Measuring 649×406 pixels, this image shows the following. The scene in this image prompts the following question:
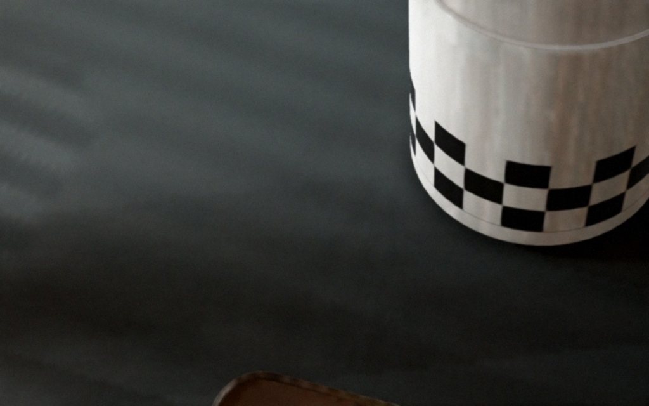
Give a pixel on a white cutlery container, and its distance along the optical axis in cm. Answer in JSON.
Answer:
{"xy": [506, 146], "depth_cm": 47.4}

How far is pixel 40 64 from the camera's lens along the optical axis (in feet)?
2.005

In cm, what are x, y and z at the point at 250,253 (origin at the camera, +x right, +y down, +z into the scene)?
(-3.2, 2.2, 53.7)

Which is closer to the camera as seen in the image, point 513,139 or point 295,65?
point 513,139

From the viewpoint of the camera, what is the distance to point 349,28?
614mm

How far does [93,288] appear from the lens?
0.530 meters

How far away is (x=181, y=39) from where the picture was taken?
61.6cm

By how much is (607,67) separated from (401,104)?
16.1 cm

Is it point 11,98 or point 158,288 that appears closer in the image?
point 158,288

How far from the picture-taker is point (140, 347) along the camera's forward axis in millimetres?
511

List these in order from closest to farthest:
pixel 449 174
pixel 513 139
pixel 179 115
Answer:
pixel 513 139, pixel 449 174, pixel 179 115

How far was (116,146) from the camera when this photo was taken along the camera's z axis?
577 mm

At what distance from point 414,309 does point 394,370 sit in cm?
3.0

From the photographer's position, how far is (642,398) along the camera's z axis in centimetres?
48.5

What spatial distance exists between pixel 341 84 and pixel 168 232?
0.112m

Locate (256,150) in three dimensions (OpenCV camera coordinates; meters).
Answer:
(-0.031, -0.024, 0.571)

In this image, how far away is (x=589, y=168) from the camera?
0.480m

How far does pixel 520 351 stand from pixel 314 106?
0.157m
